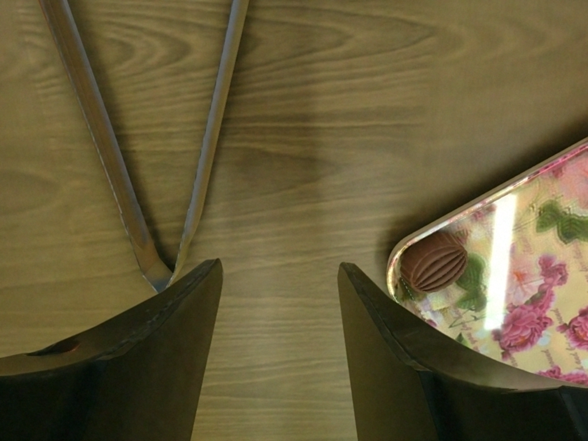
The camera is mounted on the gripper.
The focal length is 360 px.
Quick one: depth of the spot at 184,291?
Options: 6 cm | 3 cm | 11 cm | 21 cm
11 cm
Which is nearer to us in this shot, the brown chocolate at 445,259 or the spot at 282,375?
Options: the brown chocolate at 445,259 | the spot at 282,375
the brown chocolate at 445,259
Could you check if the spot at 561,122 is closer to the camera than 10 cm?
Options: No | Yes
No
